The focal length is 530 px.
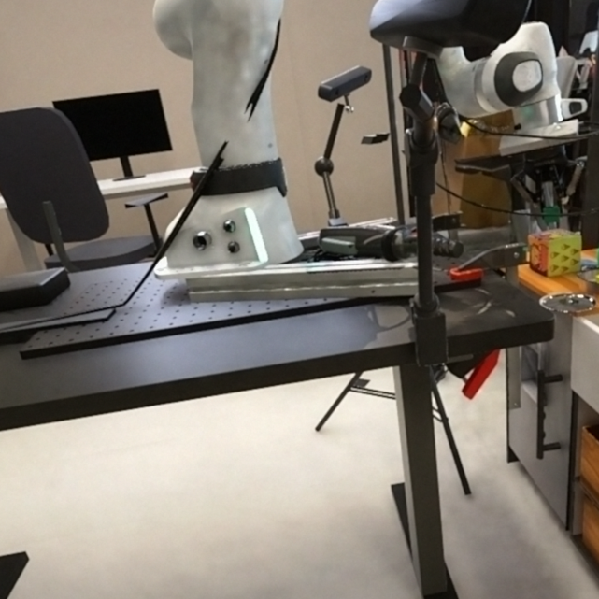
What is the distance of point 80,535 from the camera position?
1432 mm

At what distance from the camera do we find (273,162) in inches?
29.89

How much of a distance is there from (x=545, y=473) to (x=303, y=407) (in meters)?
0.904

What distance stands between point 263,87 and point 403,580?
3.280ft

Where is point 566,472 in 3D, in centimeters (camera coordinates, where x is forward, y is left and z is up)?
(104.1, -55.7, -36.1)

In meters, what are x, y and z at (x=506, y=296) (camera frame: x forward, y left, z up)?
(0.653, -0.263, 0.003)

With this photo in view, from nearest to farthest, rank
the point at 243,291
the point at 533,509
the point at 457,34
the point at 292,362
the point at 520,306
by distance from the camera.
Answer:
1. the point at 457,34
2. the point at 292,362
3. the point at 520,306
4. the point at 243,291
5. the point at 533,509

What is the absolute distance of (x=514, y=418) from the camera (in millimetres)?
1310

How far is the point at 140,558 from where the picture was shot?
1312mm

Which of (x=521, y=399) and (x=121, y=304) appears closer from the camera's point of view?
(x=121, y=304)

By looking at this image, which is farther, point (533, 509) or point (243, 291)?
point (533, 509)

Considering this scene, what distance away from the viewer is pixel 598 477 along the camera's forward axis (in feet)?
2.984

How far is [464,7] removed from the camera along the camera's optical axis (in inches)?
10.52

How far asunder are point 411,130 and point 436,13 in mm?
167

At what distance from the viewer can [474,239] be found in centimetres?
177.0

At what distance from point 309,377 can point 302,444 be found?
3.749ft

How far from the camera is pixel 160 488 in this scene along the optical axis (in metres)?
1.570
